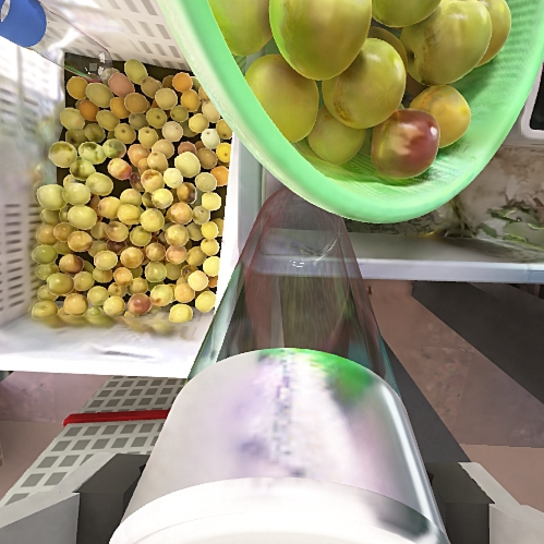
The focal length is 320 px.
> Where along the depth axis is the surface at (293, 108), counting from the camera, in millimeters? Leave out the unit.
169
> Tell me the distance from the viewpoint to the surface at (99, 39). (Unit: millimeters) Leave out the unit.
476
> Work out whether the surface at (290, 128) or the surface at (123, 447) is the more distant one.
surface at (123, 447)
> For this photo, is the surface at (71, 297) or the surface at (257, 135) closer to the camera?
surface at (257, 135)
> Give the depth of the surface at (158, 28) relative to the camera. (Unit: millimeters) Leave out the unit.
421
